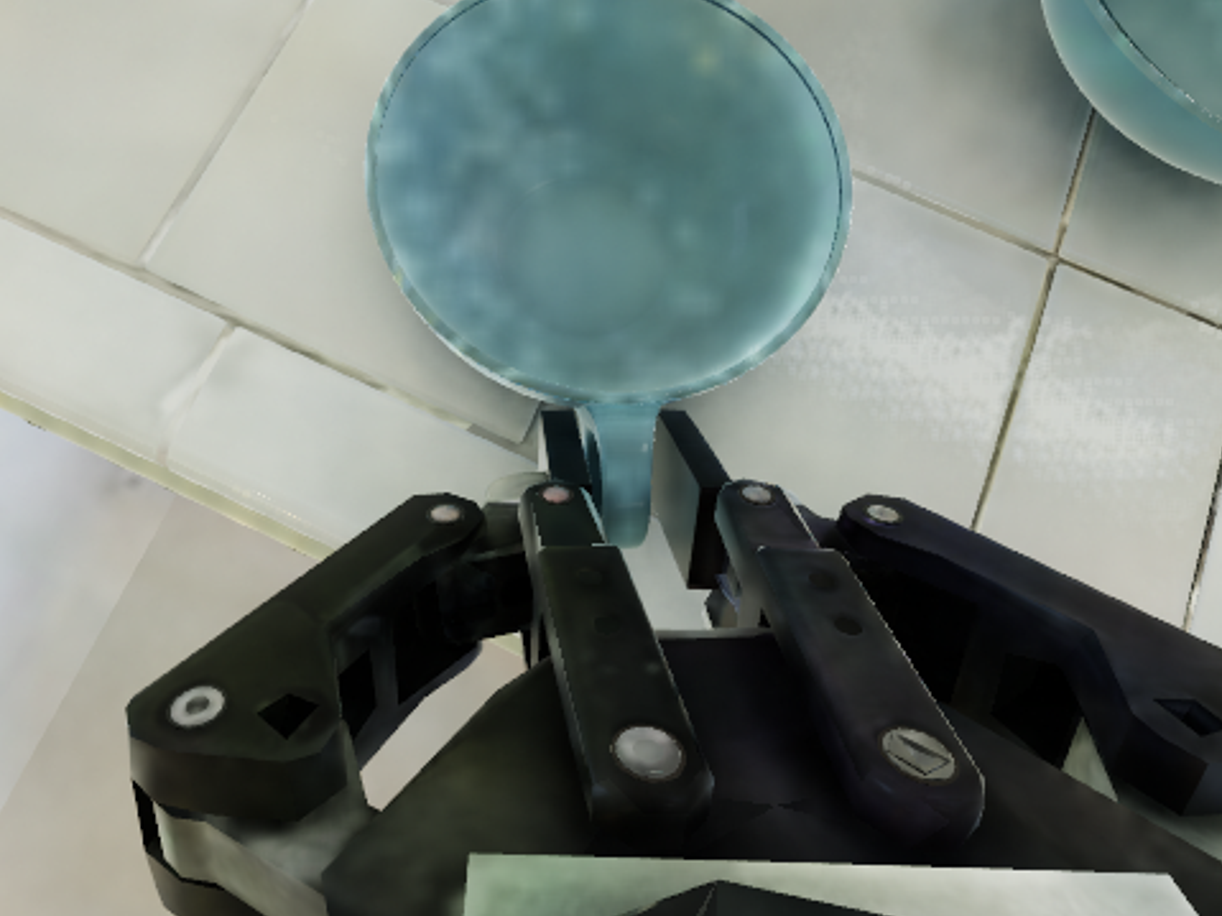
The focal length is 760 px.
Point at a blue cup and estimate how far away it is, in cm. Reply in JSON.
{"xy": [588, 192], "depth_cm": 20.6}
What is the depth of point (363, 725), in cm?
10.3
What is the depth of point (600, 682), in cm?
7.9
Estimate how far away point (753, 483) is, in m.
0.129
